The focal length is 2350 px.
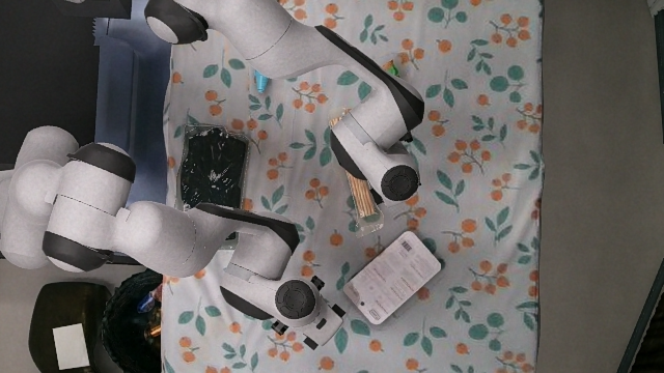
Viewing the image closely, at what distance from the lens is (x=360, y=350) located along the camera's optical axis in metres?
4.495

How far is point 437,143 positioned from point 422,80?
4.96 inches

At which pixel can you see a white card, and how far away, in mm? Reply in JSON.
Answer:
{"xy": [67, 359], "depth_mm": 5054}

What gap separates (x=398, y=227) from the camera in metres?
4.514

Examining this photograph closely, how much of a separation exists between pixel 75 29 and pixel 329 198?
2.921 feet

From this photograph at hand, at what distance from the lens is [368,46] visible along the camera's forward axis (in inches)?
178.92

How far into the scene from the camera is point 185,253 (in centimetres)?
388.9

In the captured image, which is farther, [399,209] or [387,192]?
[399,209]

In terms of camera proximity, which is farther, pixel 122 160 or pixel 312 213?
pixel 312 213

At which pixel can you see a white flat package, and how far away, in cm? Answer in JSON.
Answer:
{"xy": [380, 292], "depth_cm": 449.1}

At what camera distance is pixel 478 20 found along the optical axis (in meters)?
4.547

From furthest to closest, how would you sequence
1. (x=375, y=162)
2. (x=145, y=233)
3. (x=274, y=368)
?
(x=274, y=368), (x=375, y=162), (x=145, y=233)

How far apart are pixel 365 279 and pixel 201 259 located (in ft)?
2.071

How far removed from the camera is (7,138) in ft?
16.713

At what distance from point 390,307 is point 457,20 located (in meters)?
0.572

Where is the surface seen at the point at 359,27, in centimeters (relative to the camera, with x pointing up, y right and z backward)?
(30.9, 5.3, -454.8)

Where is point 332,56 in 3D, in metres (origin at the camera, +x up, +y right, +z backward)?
(0.225, 0.001, -4.051)

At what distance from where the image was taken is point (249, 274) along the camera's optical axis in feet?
13.444

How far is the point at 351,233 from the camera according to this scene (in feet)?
14.810
